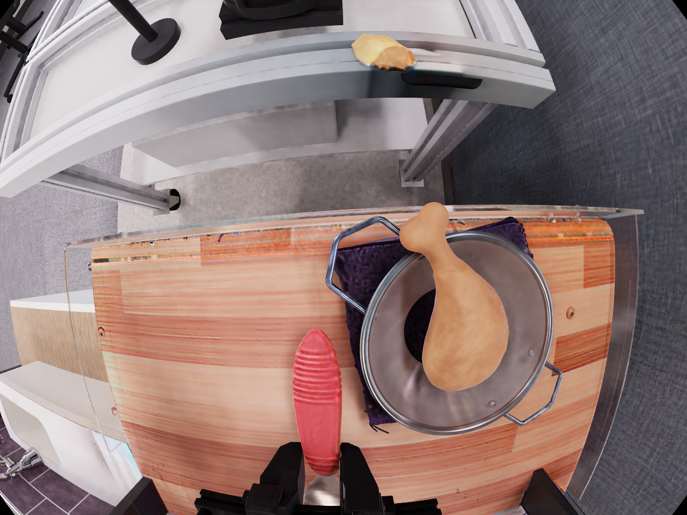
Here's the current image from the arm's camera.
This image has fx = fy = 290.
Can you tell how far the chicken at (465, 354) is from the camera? 10.3 centimetres
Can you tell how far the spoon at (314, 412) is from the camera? 11.3 centimetres
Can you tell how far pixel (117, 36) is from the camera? 20.4 centimetres
